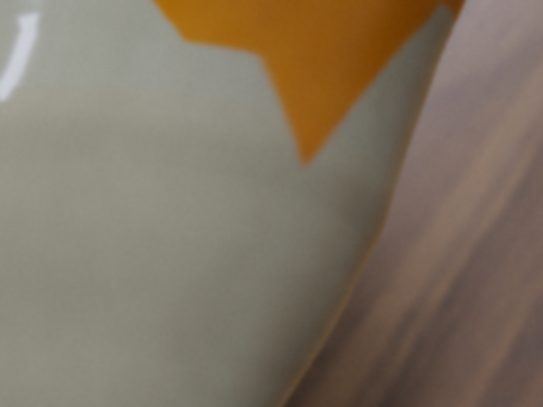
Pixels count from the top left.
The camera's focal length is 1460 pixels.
Camera distance of the surface at (178, 317)? A rough figure will do.
Answer:
12 centimetres or so.
What distance separates the surface at (94, 243) from the camera? A rough figure will do.
Answer:
Close to 12 centimetres.
What's the distance from my viewpoint to the surface at (243, 182)? A rough figure will do.
Answer:
The camera is 12 centimetres from the surface at (243, 182).
